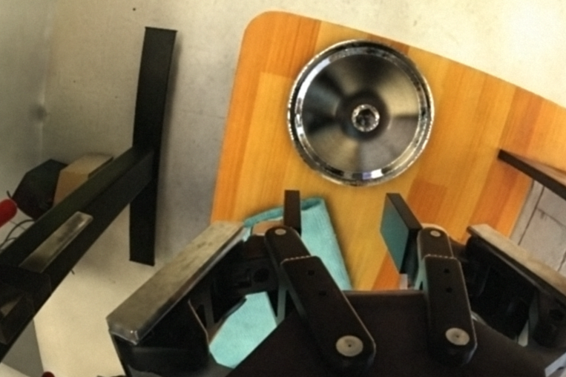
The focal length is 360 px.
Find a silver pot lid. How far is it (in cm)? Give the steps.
Position in the image: (348, 119)
Edges: (360, 39), (360, 186)
Size in the image = 186 - 39 = 147 px
True size ~ 9.8 cm
Distance from the camera = focal length * true size / size in the image = 360 * 9.8 / 147 = 24.0 cm
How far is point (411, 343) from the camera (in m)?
0.08
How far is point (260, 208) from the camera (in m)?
0.26
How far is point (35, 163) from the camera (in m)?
0.84
